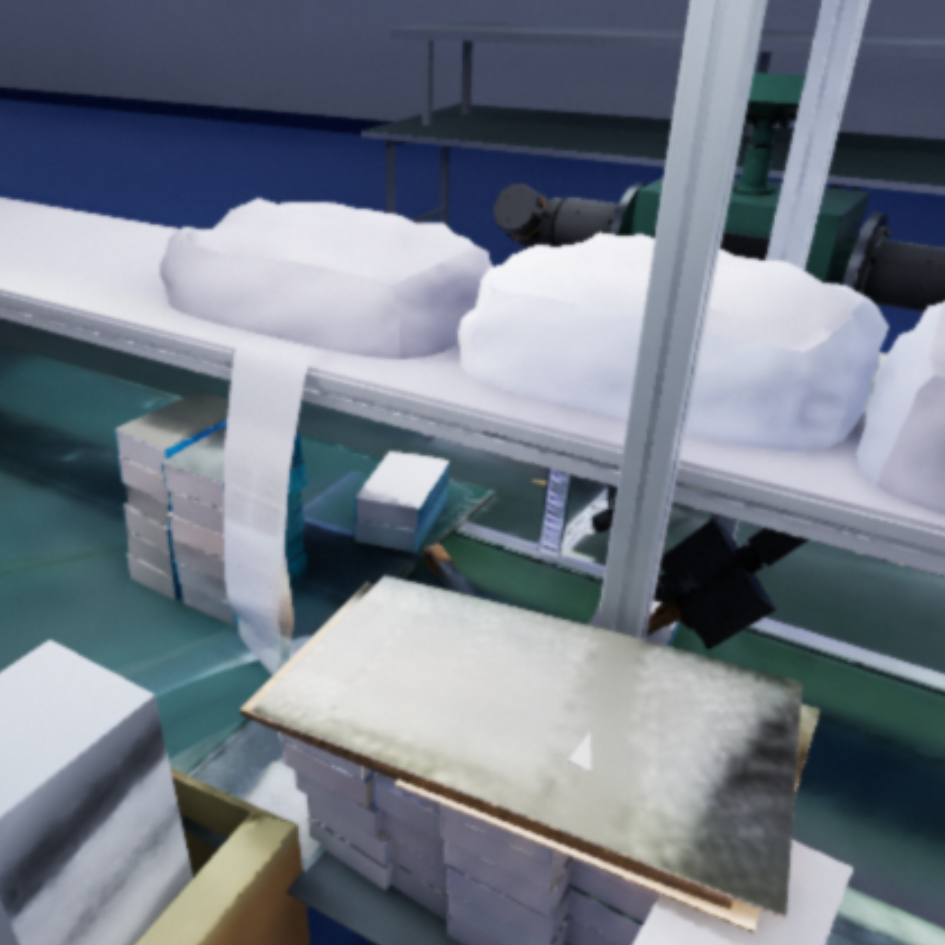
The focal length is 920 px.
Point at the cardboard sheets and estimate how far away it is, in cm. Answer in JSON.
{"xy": [396, 645], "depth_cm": 94.5}
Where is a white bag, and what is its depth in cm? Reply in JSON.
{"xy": [420, 286], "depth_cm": 103.9}
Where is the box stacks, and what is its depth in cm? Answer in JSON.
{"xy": [160, 569], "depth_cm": 140.5}
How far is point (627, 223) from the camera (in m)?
1.58
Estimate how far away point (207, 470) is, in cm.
122.5
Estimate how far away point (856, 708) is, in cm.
120.9
